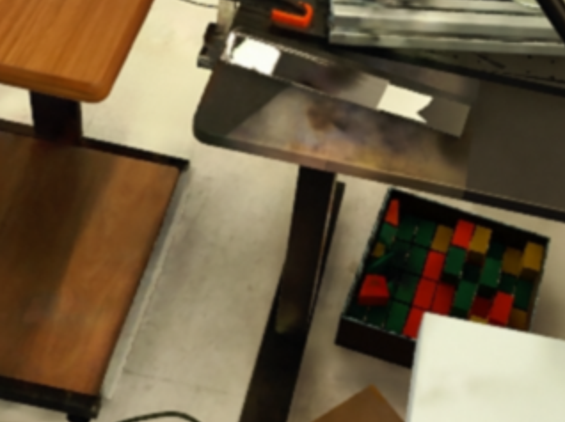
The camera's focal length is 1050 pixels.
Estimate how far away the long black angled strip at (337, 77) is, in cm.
102.9
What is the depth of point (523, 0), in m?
1.081
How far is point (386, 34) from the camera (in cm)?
105.2
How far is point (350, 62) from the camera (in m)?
1.045
